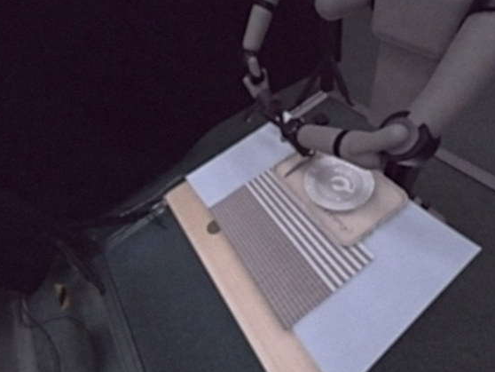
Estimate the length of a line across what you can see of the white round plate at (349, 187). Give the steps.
Real span ~ 20.6 cm
Edge pixels: (306, 173), (368, 197)
Span in pixels = sqrt((368 - 306)**2 + (197 - 173)**2) = 66 px
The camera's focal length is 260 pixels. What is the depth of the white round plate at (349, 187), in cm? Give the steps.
Depth = focal length * real span / span in pixels = 260 * 20.6 / 66 = 81.2 cm
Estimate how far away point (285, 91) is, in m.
2.290
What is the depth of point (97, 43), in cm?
126.4
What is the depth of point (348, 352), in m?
0.573
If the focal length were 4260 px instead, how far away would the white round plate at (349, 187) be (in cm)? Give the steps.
Depth = focal length * real span / span in pixels = 4260 * 20.6 / 66 = 1329.6 cm
